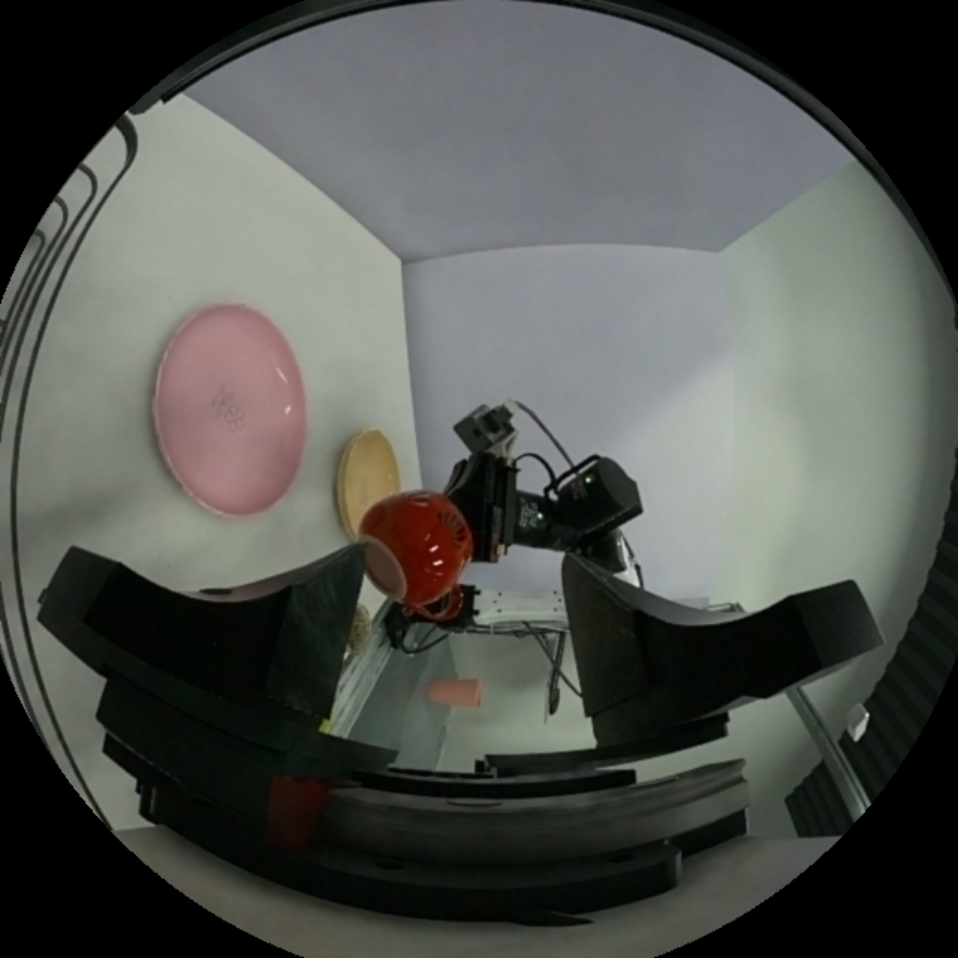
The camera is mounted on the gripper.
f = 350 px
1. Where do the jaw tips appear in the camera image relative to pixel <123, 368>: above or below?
The jaw tips appear below pixel <123, 368> in the camera image.
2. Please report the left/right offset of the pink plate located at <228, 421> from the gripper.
23 centimetres to the left to line up with the pink plate located at <228, 421>.
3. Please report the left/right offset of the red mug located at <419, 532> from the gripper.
3 centimetres to the left to line up with the red mug located at <419, 532>.
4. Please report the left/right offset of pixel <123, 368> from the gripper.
25 centimetres to the left to line up with pixel <123, 368>.
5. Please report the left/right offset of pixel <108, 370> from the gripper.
26 centimetres to the left to line up with pixel <108, 370>.
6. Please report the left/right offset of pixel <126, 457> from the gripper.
25 centimetres to the left to line up with pixel <126, 457>.
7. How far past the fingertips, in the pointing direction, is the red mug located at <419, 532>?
The red mug located at <419, 532>: 5 centimetres.
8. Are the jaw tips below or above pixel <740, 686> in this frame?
The jaw tips appear above pixel <740, 686> in the frame.
